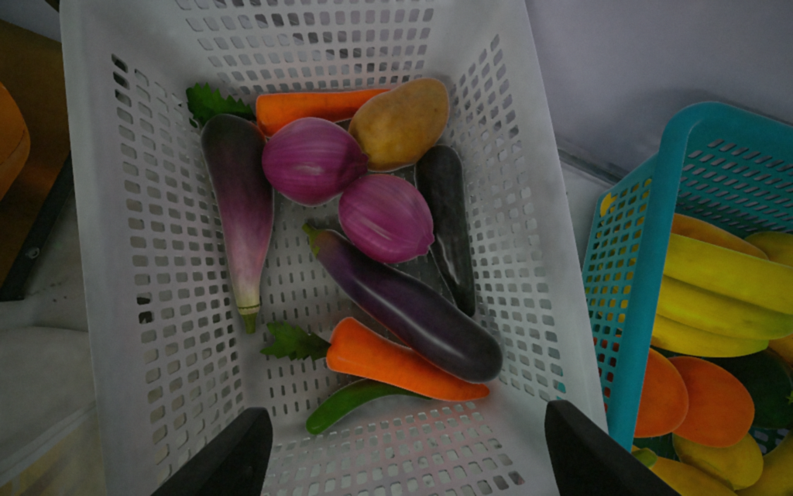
- The purple onion seen at column 368, row 205: how do the jaws need to move on all three axes to get there?
a: 2.3 centimetres to the left, 2.4 centimetres down, 14.0 centimetres forward
b: 2.3 centimetres to the left, 2.4 centimetres up, 14.0 centimetres forward
c: 2.3 centimetres to the right, 2.4 centimetres down, 14.0 centimetres forward
d: 2.3 centimetres to the right, 2.4 centimetres up, 14.0 centimetres forward
- b
- Operator question: is the orange carrot seen at column 380, row 359 on the right of the gripper?
a: Yes
b: No
- b
- pointing at the brown potato seen at column 396, row 122: required horizontal and vertical move
a: 0.4 centimetres to the left, 7.4 centimetres down
b: 0.4 centimetres to the left, 7.4 centimetres up
- b
- What is the lateral distance, with direction, from the gripper tips to the teal plastic basket seen at column 677, row 139?
a: 17.9 centimetres to the left
b: 17.9 centimetres to the right
- b
- The white plastic basket seen at column 149, row 46 and the dark purple eggplant seen at column 435, row 324, which one is more close to the robot fingers?
a: the dark purple eggplant
b: the white plastic basket
- a
